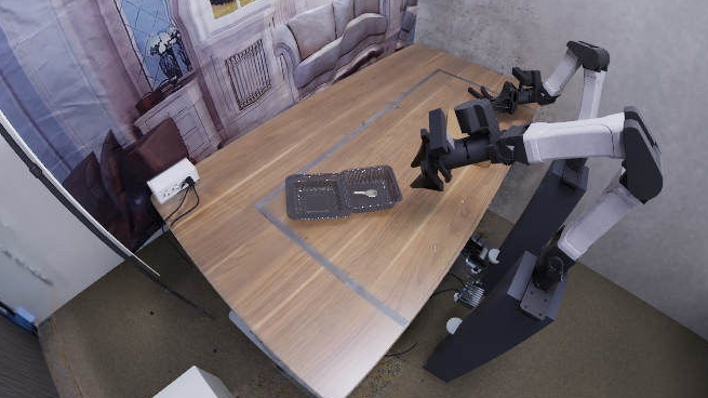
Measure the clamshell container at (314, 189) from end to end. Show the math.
Physical size ≈ 27.8 cm
Endpoints: (286, 200), (399, 187)
Apparent size = √((399 − 286)² + (200 − 187)²) = 114 px
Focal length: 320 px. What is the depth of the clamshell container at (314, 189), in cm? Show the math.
Depth = focal length × physical size / apparent size = 320 × 27.8 / 114 = 78.0 cm
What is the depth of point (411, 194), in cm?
81.7
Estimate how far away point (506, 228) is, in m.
1.734
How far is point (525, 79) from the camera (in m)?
0.910
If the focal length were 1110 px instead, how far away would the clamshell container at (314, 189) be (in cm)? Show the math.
Depth = focal length × physical size / apparent size = 1110 × 27.8 / 114 = 270.7 cm
